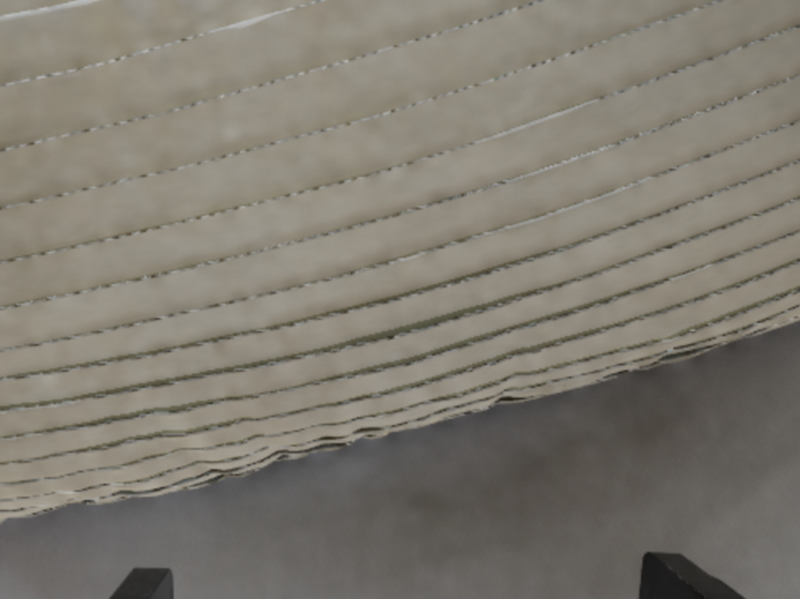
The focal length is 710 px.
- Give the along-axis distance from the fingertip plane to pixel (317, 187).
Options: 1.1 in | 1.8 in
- 1.1 in
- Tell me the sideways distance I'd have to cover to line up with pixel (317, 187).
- 0.7 in to the left
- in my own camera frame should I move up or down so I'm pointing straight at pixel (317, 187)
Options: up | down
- up
